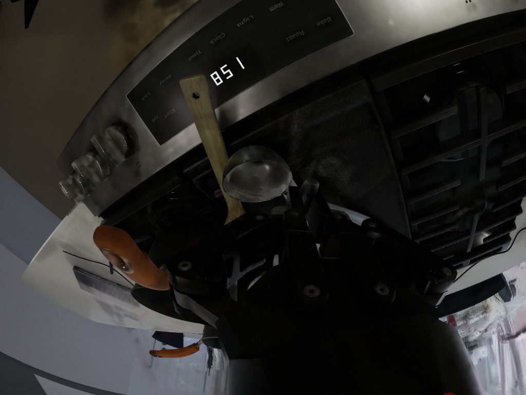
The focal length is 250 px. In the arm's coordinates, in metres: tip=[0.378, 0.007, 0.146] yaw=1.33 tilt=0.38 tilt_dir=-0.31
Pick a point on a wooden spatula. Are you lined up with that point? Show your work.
Wooden spatula: pixel (202, 114)
Where the gripper would land: (295, 126)
Offset right in the image ≈ -0.091 m
Offset up in the image ≈ 0.011 m
Image right, in the arm's axes = (cos(yaw), sin(yaw)) = (cos(1.33), sin(1.33)) = (0.238, 0.971)
Image up, in the arm's axes = (-sin(yaw), cos(yaw)) = (-0.971, 0.238)
Move = offset right · image right + offset up · image up = -0.091 · (0.238, 0.971) + 0.011 · (-0.971, 0.238) = (-0.032, -0.086) m
Goal = tip + move = (0.378, 0.007) + (-0.032, -0.086) = (0.346, -0.079) m
Length of the move = √((-0.032)² + (-0.086)²) = 0.092 m
Lined up (within 0.02 m)? 0.092 ≥ 0.02, so no
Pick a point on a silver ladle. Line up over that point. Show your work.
Silver ladle: pixel (252, 183)
Where the gripper would land: (295, 126)
Offset right in the image ≈ -0.038 m
Offset up in the image ≈ -0.069 m
Image right, in the arm's axes = (cos(yaw), sin(yaw)) = (cos(1.33), sin(1.33)) = (0.238, 0.971)
Image up, in the arm's axes = (-sin(yaw), cos(yaw)) = (-0.971, 0.238)
Move = offset right · image right + offset up · image up = -0.038 · (0.238, 0.971) + (-0.069) · (-0.971, 0.238) = (0.058, -0.053) m
Goal = tip + move = (0.378, 0.007) + (0.058, -0.053) = (0.436, -0.046) m
Length of the move = √(0.058² + (-0.053)²) = 0.079 m
Lined up before the move (within 0.02 m)? 0.079 ≥ 0.02, so no
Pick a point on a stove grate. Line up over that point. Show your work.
Stove grate: pixel (453, 54)
Where the gripper would land: (295, 126)
Offset right in the image ≈ 0.134 m
Offset up in the image ≈ 0.116 m
Image right, in the arm's axes = (cos(yaw), sin(yaw)) = (cos(1.33), sin(1.33)) = (0.238, 0.971)
Image up, in the arm's axes = (-sin(yaw), cos(yaw)) = (-0.971, 0.238)
Move = offset right · image right + offset up · image up = 0.134 · (0.238, 0.971) + 0.116 · (-0.971, 0.238) = (-0.081, 0.158) m
Goal = tip + move = (0.378, 0.007) + (-0.081, 0.158) = (0.297, 0.165) m
Length of the move = √((-0.081)² + 0.158²) = 0.178 m
Lined up before the move (within 0.02 m)? 0.178 ≥ 0.02, so no
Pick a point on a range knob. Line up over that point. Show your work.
Range knob: pixel (87, 165)
Where the gripper would land: (295, 126)
Offset right in the image ≈ -0.290 m
Offset up in the image ≈ -0.089 m
Image right, in the arm's axes = (cos(yaw), sin(yaw)) = (cos(1.33), sin(1.33)) = (0.238, 0.971)
Image up, in the arm's axes = (-sin(yaw), cos(yaw)) = (-0.971, 0.238)
Move = offset right · image right + offset up · image up = -0.290 · (0.238, 0.971) + (-0.089) · (-0.971, 0.238) = (0.017, -0.303) m
Goal = tip + move = (0.378, 0.007) + (0.017, -0.303) = (0.395, -0.296) m
Length of the move = √(0.017² + (-0.303)²) = 0.303 m
Lined up before the move (within 0.02 m)? 0.303 ≥ 0.02, so no
